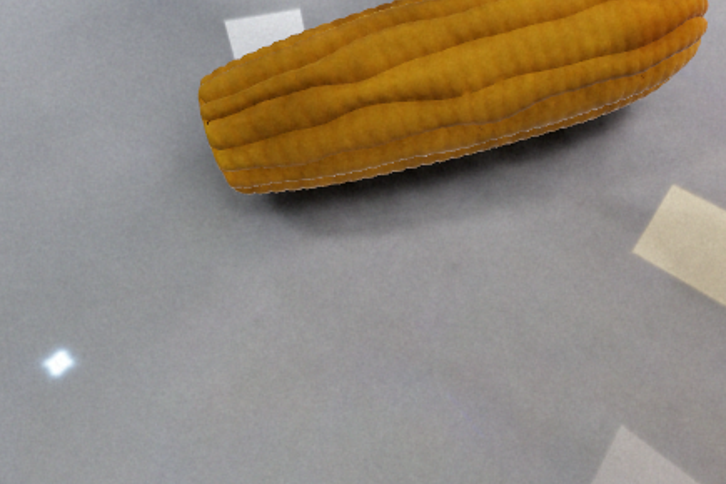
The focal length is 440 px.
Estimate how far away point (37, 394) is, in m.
0.119
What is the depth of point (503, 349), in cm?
11.9
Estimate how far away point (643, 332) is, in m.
0.119
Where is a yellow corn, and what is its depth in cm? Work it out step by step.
Pixel: (638, 22)
Edge pixels: (207, 140), (707, 0)
Apparent size = sqrt((707 - 207)^2 + (140 - 0)^2) = 519 px
Real size ≈ 14.8 cm
Depth = focal length * real size / apparent size = 440 * 14.8 / 519 = 12.5 cm
